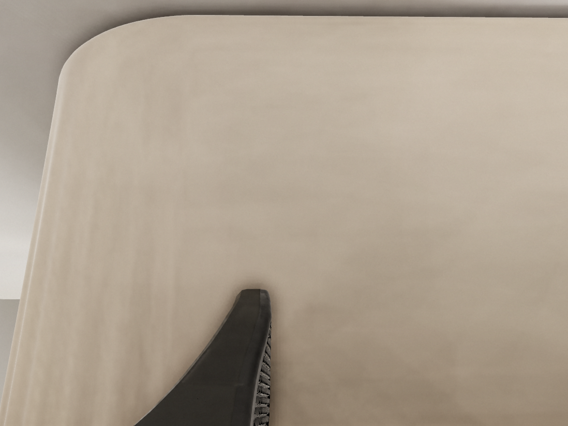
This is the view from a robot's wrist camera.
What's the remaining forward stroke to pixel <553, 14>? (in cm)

8.1 centimeters ahead.

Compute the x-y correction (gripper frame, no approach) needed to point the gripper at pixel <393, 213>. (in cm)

The alignment correction needed for pixel <393, 213> in gripper coordinates is 2.0 centimeters to the left and 1.4 centimeters up.

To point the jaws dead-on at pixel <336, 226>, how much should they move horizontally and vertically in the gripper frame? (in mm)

It's 35 millimeters to the left and 12 millimeters up.

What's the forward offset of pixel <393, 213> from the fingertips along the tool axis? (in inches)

Estimated 1.1 inches.

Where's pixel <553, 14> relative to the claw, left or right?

right

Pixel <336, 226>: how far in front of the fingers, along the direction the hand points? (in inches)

1.0 inches from the fingertips.

